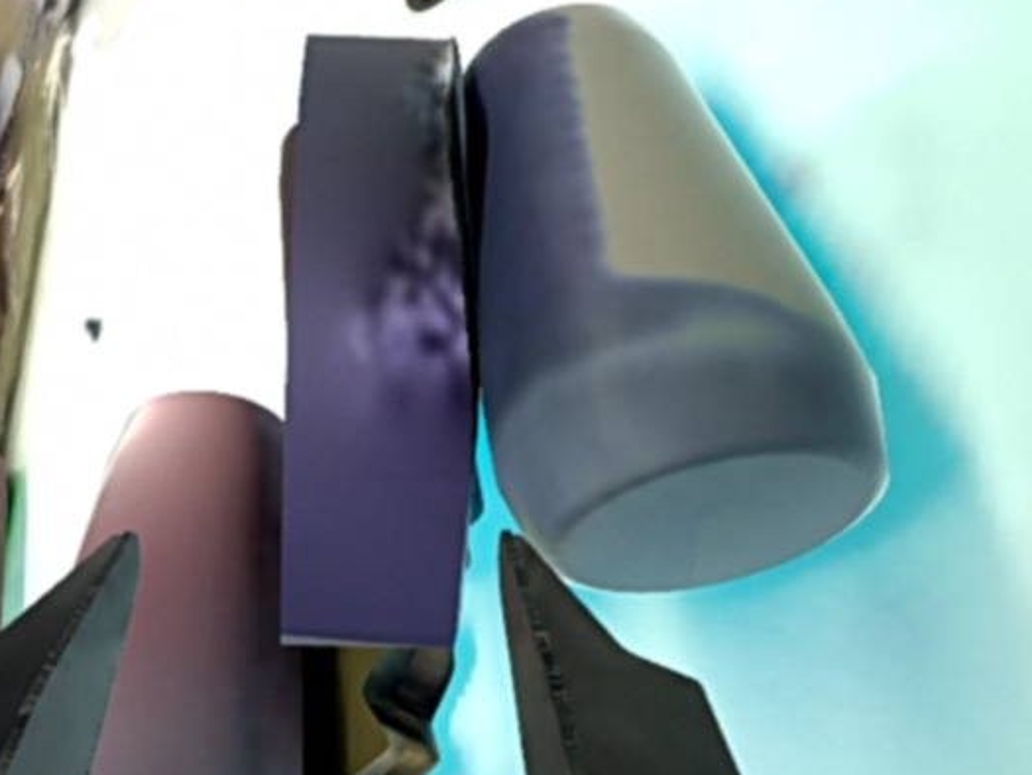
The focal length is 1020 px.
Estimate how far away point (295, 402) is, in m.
0.17
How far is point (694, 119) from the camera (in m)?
0.18
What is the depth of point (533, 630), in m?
0.10
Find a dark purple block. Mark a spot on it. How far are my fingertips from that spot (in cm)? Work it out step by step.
Where the fingertips would meet: pixel (318, 548), depth: about 12.4 cm
Dark purple block: pixel (341, 545), depth: about 17.5 cm
Ahead = object depth - fingertip depth = 17.5 - 12.4 = 5.1 cm
Right of the fingertips: about 0.1 cm
Down from the fingertips: about 1.4 cm
Total distance = sqrt(ahead^2 + right^2 + down^2) = sqrt(5.1^2 + 0.1^2 + 1.4^2) = 5.3 cm
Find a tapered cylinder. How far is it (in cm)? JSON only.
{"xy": [649, 382], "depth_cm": 14.0}
